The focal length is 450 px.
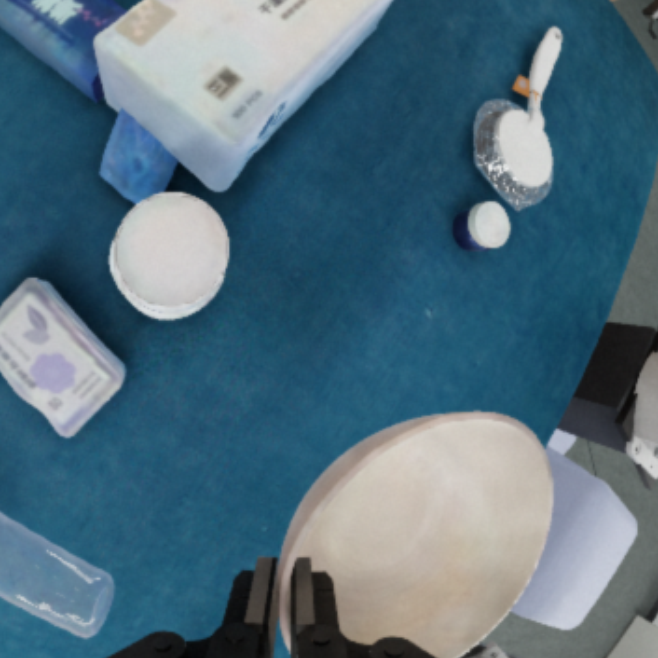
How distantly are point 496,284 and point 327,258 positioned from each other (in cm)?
16.7

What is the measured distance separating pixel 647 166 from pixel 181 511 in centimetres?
69.4

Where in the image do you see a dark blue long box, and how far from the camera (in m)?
[49, 10], 0.190 m

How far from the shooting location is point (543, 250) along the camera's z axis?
0.41 m

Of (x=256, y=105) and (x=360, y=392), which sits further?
(x=360, y=392)

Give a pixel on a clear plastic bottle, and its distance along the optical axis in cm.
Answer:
(60, 575), 22.3 cm

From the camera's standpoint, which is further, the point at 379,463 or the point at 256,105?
the point at 256,105

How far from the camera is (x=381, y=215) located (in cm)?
33.5

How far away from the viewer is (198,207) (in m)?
0.19

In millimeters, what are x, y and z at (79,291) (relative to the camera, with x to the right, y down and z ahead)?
(-162, -26, 258)

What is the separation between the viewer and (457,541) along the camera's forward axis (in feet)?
0.61

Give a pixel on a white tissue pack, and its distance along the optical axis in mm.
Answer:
(273,19), 198 mm

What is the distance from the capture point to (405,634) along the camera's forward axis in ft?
0.54

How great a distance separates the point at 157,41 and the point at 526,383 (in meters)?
0.41

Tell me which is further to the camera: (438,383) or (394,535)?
(438,383)

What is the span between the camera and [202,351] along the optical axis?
294 mm

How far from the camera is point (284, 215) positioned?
0.31 metres

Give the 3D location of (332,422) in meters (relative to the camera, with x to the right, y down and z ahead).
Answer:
(0.003, 0.071, 0.335)

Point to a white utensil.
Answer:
(504, 159)

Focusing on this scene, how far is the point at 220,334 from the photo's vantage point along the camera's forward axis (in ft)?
0.98

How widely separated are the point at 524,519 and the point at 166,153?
27.0 cm
